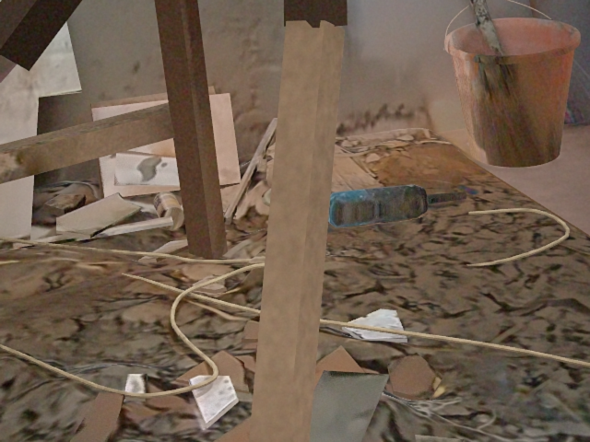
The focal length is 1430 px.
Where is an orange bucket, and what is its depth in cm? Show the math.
Position in the image: (499, 90)
Edge pixels: (454, 74), (567, 95)
Apparent span = √((567 - 454)² + (95 - 74)²) = 115 px
Real span ≈ 20.1 cm
Depth = focal length × real span / apparent span = 1430 × 20.1 / 115 = 249.9 cm
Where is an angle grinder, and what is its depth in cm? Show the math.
Position in the image: (387, 199)
Edge pixels: (394, 186), (398, 219)
Apparent span = √((398 - 394)² + (219 - 186)²) = 33 px
Real span ≈ 5.5 cm
Depth = focal length × real span / apparent span = 1430 × 5.5 / 33 = 238.3 cm
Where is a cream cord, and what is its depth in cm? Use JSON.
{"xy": [128, 394], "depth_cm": 179.8}
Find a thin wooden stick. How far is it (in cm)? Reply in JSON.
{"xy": [265, 145], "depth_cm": 253.6}
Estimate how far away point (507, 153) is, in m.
2.52
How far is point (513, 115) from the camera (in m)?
2.48
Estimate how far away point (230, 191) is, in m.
2.45
